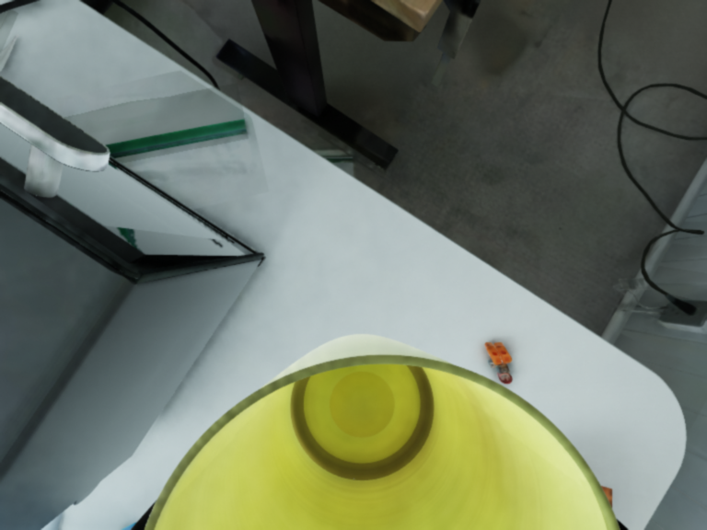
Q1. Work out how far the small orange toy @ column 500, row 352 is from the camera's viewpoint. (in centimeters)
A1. 33.9 centimeters or so.

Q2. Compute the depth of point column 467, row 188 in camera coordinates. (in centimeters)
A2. The depth is 111.4 centimeters.

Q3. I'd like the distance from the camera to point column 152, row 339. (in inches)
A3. The camera is 8.2 inches from point column 152, row 339.

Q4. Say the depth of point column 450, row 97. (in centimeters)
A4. Depth: 112.8 centimeters.

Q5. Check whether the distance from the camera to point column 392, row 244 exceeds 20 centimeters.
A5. yes

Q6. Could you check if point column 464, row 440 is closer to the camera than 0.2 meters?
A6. yes

